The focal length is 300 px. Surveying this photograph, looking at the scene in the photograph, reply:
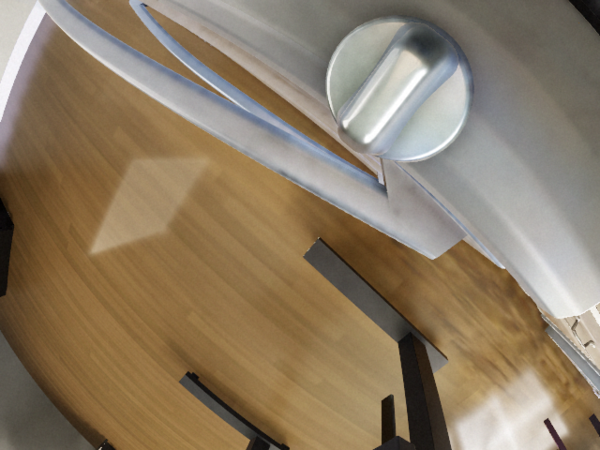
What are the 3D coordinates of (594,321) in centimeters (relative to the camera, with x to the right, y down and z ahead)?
(42.3, 13.8, 27.1)

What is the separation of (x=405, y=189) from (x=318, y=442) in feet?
5.013

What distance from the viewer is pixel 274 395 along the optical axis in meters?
1.209

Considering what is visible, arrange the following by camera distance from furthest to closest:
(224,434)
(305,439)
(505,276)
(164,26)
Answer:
(224,434), (305,439), (164,26), (505,276)

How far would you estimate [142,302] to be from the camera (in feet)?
4.162

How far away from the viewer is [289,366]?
3.808 ft

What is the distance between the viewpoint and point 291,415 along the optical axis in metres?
1.216

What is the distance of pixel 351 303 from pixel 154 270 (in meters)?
0.844

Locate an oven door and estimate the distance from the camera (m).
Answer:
(405, 224), 0.146 m

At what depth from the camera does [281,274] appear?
109.1 centimetres

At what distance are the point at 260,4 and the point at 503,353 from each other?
136.1 cm

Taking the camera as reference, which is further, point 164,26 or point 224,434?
point 224,434

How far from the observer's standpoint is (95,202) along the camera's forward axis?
4.048ft

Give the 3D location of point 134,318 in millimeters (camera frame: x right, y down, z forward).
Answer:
(-823, 464, 1304)

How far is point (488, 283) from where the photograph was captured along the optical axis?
93.7cm

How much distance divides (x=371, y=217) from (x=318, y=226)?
0.882m

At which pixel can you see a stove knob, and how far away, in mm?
[411, 109], 74 mm

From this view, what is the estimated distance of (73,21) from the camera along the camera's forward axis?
0.168 m

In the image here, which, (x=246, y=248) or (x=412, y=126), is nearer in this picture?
(x=412, y=126)
